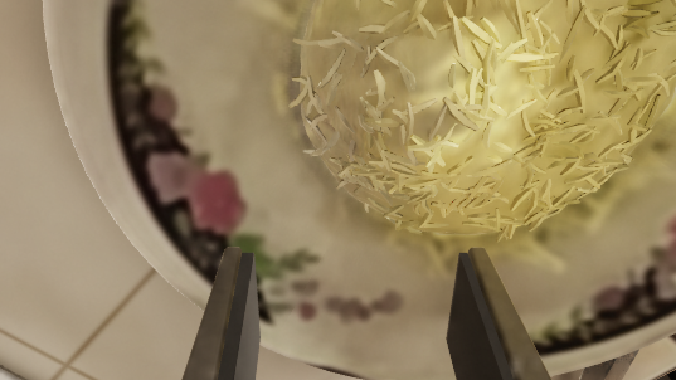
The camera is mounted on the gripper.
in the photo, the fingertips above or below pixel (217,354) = above
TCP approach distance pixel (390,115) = 32 mm
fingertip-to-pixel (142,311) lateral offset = 85 mm left
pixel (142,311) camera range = 259 mm
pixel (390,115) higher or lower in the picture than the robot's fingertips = higher
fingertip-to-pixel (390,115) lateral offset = 10 mm right
